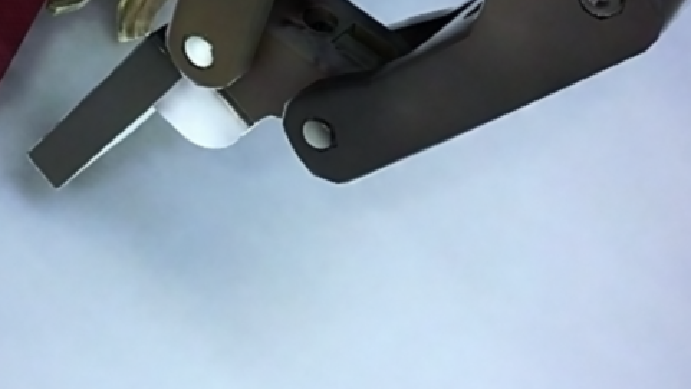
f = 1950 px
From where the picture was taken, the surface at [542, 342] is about 35.3 centimeters away.
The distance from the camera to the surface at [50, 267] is 29.5 centimeters.
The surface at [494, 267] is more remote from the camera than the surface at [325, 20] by 9.0 centimeters.
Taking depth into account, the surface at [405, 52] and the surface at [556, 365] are 10.6 centimeters apart.
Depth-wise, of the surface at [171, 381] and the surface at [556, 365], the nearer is the surface at [171, 381].
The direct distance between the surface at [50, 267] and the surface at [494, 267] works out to 9.3 centimeters.
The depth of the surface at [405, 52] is 26.5 centimeters.
